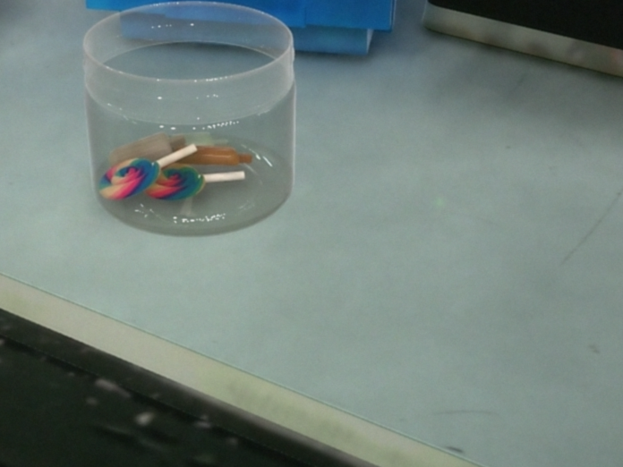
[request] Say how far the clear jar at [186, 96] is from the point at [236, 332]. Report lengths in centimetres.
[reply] About 8.5 centimetres.
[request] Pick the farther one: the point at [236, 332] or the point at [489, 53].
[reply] The point at [489, 53].
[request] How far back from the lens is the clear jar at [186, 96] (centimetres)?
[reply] About 40.6 centimetres.
